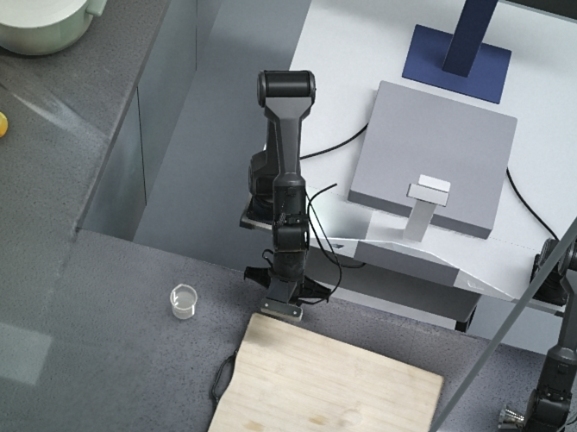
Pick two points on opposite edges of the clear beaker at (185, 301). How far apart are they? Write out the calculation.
Physical span ≈ 4.6 cm
Edge pixels: (170, 299), (195, 303)
Span in the image = √((195 − 170)² + (303 − 299)²) = 25 px
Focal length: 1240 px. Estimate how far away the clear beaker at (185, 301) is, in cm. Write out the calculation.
Depth = focal length × physical span ÷ span in the image = 1240 × 4.6 ÷ 25 = 228.2 cm
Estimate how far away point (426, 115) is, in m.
2.57
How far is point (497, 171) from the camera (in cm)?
254.0
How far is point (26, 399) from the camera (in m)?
2.21
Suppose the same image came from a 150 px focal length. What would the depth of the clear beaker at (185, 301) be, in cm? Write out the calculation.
Depth = focal length × physical span ÷ span in the image = 150 × 4.6 ÷ 25 = 27.6 cm
